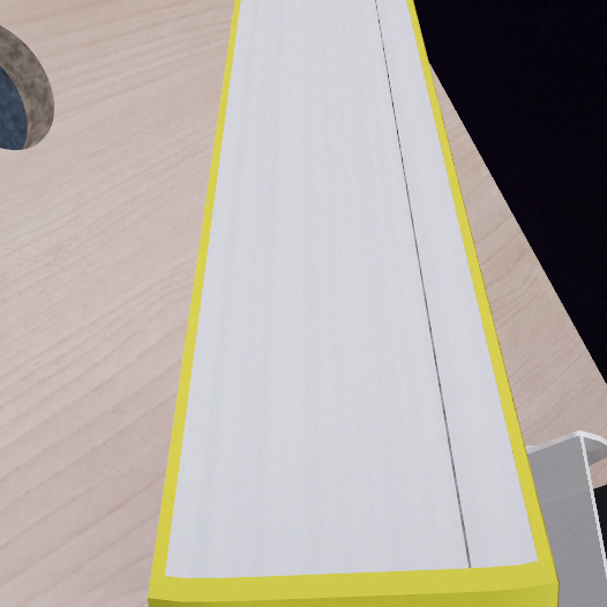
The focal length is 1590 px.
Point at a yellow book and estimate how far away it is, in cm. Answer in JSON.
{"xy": [382, 373], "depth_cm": 7.1}
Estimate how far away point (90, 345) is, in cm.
52.7
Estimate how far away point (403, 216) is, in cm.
8.7
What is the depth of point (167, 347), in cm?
55.2
